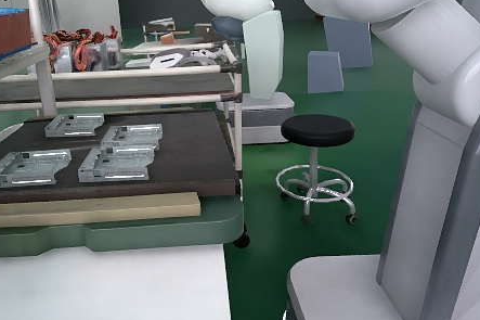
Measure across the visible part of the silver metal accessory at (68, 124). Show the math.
Real span ≈ 13.9 cm
Opposite edges: (46, 125), (102, 124)
Apparent span = √((102 − 46)² + (125 − 124)²) = 56 px
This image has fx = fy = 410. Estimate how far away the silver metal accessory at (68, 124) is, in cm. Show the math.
Distance from the camera = focal length × real span ÷ apparent span = 410 × 13.9 ÷ 56 = 101.8 cm
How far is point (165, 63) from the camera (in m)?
1.942
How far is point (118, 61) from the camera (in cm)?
222.1
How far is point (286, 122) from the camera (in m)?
1.919
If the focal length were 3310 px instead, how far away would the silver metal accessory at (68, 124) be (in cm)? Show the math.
Distance from the camera = focal length × real span ÷ apparent span = 3310 × 13.9 ÷ 56 = 821.6 cm
